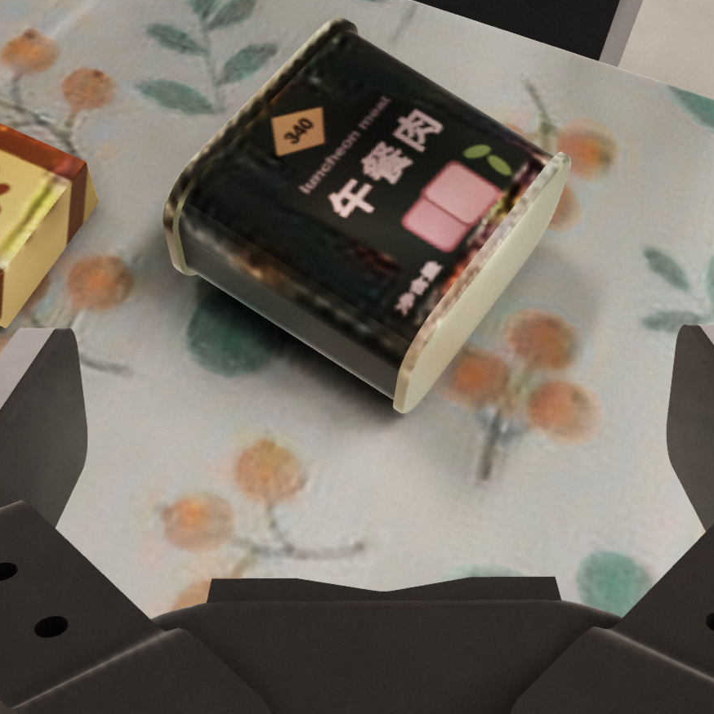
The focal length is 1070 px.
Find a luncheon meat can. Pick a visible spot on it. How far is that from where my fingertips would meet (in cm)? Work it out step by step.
Where the fingertips would meet: pixel (376, 368), depth ~ 16.0 cm
Luncheon meat can: pixel (394, 234), depth ~ 30.9 cm
Forward = object depth - fingertip depth = 30.9 - 16.0 = 14.9 cm
Right of the fingertips ~ 0.6 cm
Down from the fingertips ~ -3.2 cm
Distance = sqrt(forward**2 + right**2 + down**2) = sqrt(14.9**2 + 0.6**2 + (-3.2)**2) = 15.3 cm
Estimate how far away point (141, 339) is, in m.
0.35
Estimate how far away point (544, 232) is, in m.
0.38
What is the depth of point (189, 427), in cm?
33.7
